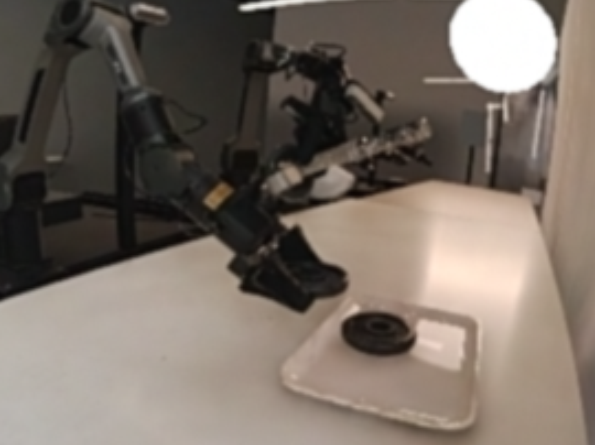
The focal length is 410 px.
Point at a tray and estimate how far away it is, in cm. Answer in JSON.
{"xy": [424, 386], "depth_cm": 39.2}
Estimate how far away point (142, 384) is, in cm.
35.5
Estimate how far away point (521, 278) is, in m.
0.78
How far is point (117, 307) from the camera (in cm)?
50.6
